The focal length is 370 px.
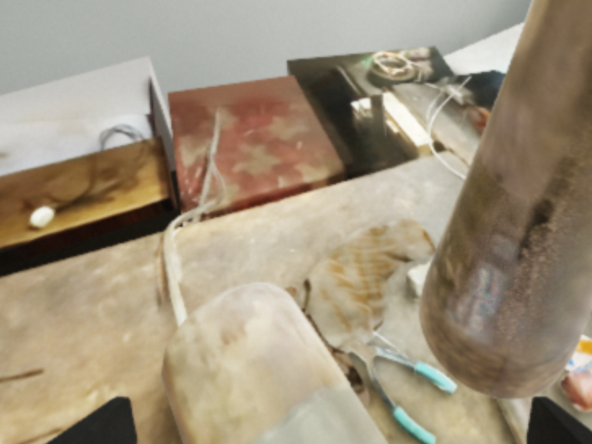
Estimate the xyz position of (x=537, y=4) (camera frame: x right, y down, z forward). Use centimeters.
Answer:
(9.1, -8.1, 11.6)

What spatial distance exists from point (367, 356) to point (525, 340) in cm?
25.7

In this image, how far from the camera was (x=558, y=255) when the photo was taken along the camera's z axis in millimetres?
160

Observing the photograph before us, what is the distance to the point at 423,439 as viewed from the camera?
15.37 inches

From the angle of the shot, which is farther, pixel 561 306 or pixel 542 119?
pixel 561 306

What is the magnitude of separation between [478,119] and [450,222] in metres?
0.551

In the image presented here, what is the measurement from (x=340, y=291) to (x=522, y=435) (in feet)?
0.736

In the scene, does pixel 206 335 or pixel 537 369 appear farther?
pixel 206 335

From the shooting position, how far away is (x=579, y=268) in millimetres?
163

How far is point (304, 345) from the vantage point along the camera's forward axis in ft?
1.138

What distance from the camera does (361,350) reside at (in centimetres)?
44.9

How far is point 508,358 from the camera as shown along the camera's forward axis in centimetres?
21.8

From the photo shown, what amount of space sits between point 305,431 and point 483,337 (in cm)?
14.8

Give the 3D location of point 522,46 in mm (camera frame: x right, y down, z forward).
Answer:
(91, -70, 128)

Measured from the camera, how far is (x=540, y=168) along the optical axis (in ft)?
0.456

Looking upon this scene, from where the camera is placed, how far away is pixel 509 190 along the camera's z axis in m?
0.156

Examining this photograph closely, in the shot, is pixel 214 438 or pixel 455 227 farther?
pixel 214 438

